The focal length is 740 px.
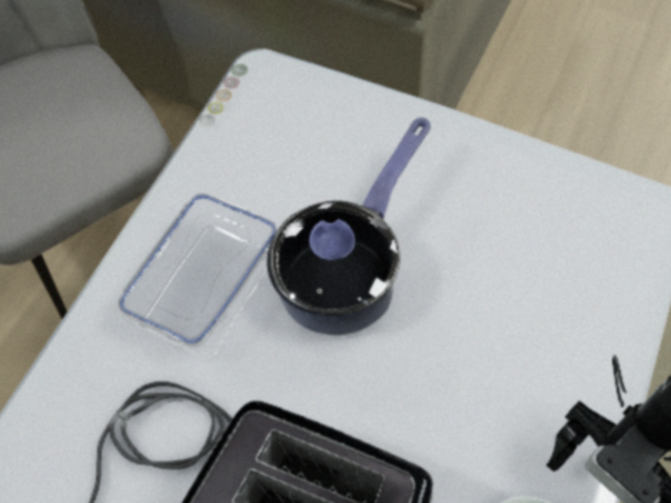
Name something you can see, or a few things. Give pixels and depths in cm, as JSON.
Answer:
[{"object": "cookware", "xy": [356, 262], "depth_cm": 94.6}, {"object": "dark blue saucepan", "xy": [299, 313], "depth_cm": 96.8}, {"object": "clear rectangular kitchenware", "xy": [209, 265], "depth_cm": 98.8}]

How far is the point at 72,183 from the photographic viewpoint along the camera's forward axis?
149.1cm

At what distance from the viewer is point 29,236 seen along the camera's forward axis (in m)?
1.46

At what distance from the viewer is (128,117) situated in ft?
5.12

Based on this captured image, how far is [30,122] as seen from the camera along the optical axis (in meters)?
1.57

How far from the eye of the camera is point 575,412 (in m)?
0.81

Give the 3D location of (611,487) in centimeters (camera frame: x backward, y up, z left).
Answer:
(-71.4, -24.0, -28.0)

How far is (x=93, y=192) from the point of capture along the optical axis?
1487 mm

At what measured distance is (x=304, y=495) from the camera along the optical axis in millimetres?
781

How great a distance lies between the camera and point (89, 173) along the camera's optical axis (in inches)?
59.06
